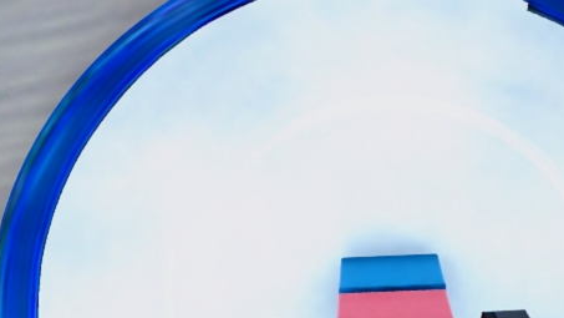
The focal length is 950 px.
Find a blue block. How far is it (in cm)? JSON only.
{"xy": [369, 276], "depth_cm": 18.3}
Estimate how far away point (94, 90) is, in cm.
15.7
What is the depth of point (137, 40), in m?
0.154
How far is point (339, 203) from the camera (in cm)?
19.4
